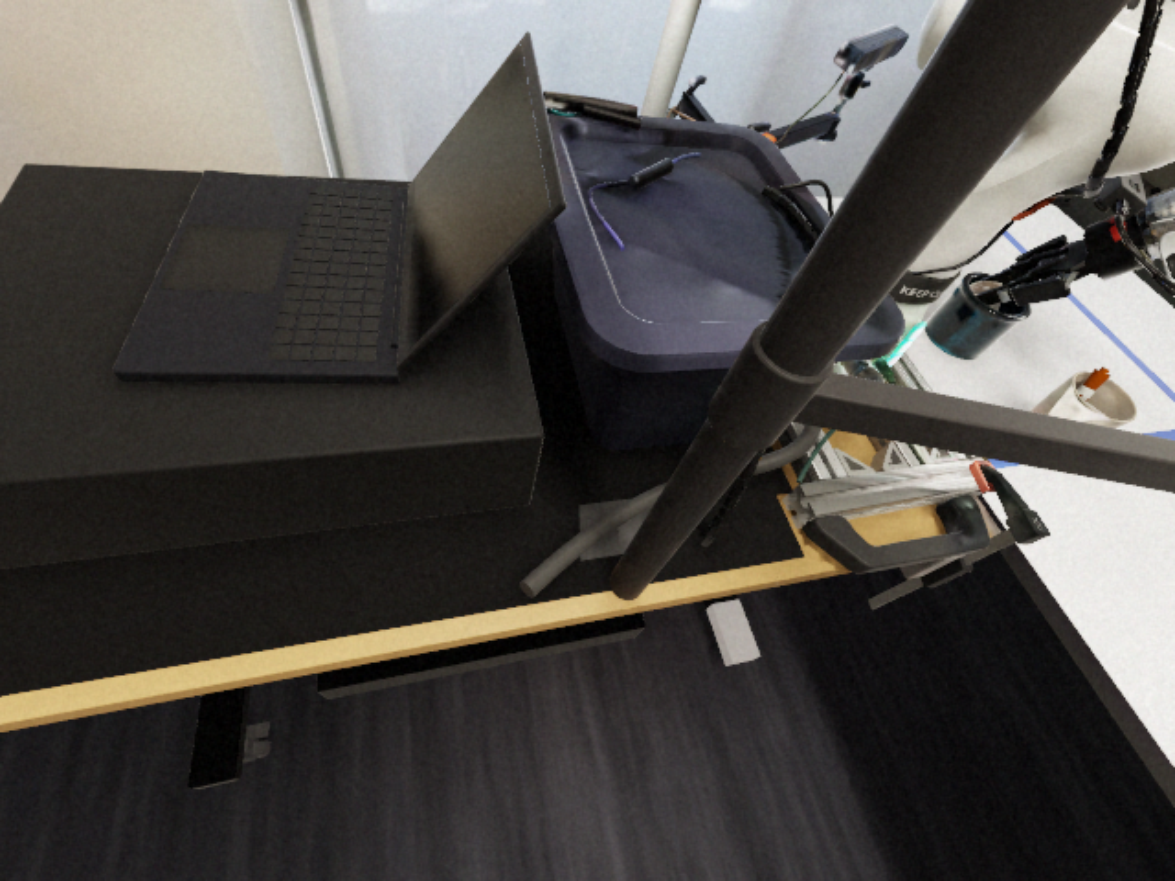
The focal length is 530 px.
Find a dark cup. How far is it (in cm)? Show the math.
Location: (972, 331)
Opposite edges: (949, 297), (998, 339)
Size in pixels = √((998 − 949)² + (339 − 297)²) = 65 px
Actual size ≈ 9.4 cm
Distance = focal length × actual size / size in pixels = 530 × 9.4 / 65 = 76.6 cm
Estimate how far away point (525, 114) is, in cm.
41.1
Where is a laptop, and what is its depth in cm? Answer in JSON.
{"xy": [329, 303], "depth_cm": 46.0}
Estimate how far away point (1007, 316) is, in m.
0.753
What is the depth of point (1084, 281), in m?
1.040
